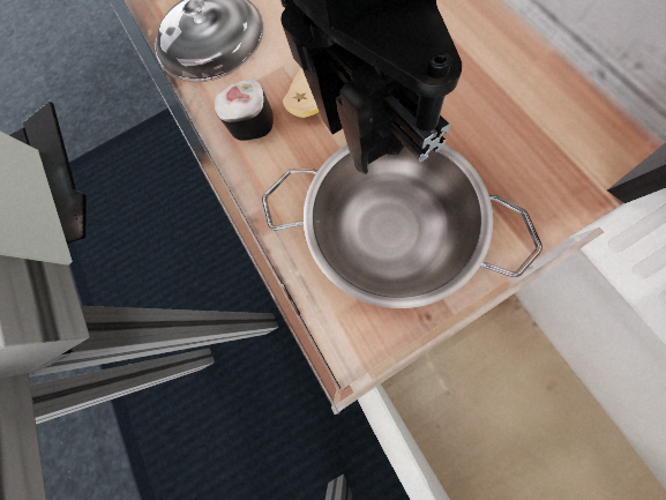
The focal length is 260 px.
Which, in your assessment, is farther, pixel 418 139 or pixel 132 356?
pixel 132 356

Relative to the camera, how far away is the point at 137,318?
27.7 centimetres

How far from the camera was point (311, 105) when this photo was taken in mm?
175

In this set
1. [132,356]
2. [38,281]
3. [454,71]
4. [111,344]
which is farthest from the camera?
[132,356]

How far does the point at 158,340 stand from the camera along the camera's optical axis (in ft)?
0.948

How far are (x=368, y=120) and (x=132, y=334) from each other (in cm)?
29.6

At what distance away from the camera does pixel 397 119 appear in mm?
82

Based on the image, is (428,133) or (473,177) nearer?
(428,133)

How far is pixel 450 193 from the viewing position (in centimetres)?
14.8

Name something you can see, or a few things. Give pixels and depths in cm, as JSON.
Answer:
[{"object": "sushi", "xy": [233, 109], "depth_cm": 16.8}, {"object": "silver pot lid", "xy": [207, 27], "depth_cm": 19.7}]

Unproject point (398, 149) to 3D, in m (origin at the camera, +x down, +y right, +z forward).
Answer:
(-0.048, 0.033, 0.122)

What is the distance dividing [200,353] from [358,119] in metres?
0.728

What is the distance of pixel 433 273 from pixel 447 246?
18mm

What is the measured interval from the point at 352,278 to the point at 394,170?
7.3 cm

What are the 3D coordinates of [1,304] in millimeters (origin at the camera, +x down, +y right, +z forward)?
(26, -158, 132)

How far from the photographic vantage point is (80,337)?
157 mm

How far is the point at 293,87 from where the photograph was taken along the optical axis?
0.184 meters

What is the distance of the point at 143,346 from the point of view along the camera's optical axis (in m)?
0.278
